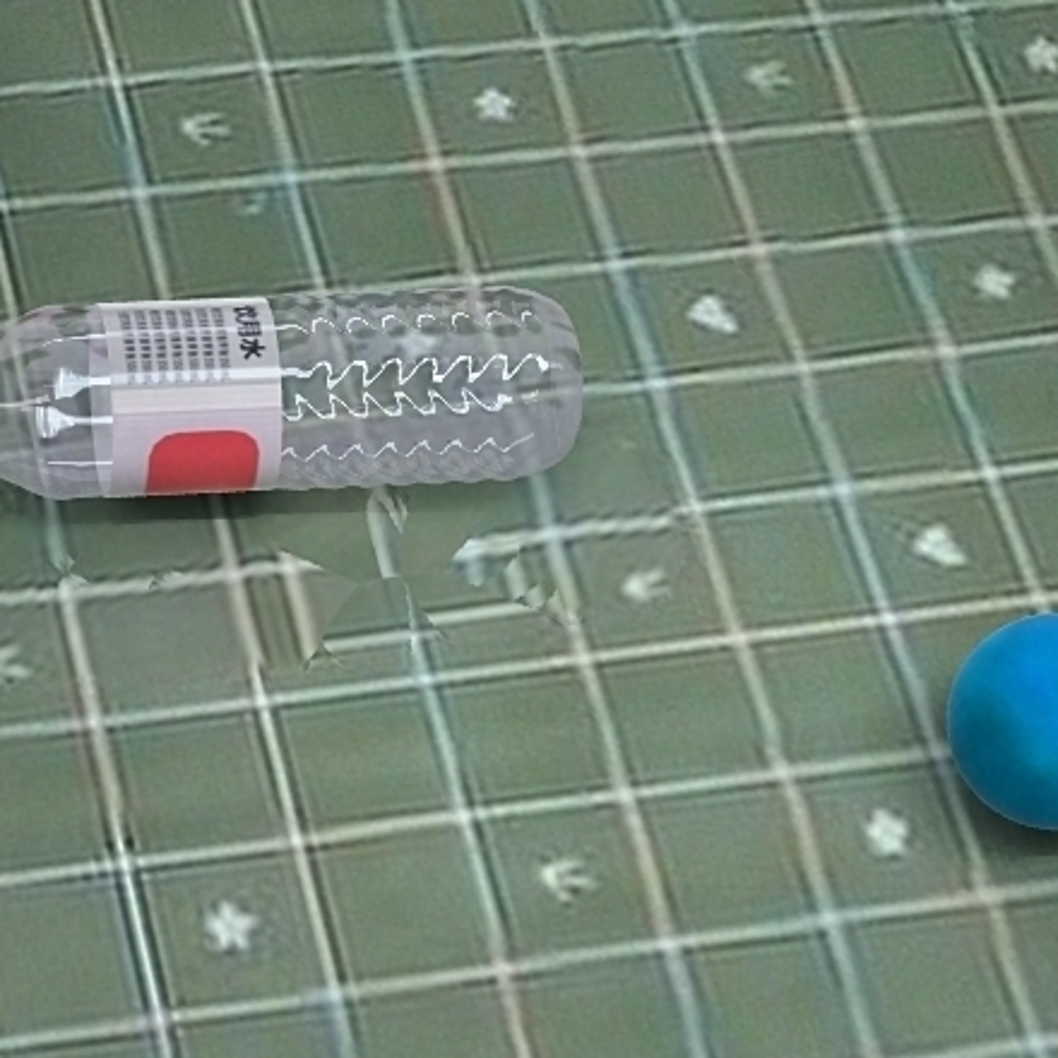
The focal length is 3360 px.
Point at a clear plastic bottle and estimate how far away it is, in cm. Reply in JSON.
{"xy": [268, 369], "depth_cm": 98.5}
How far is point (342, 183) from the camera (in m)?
1.099
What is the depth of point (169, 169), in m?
1.093
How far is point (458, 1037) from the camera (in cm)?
94.1
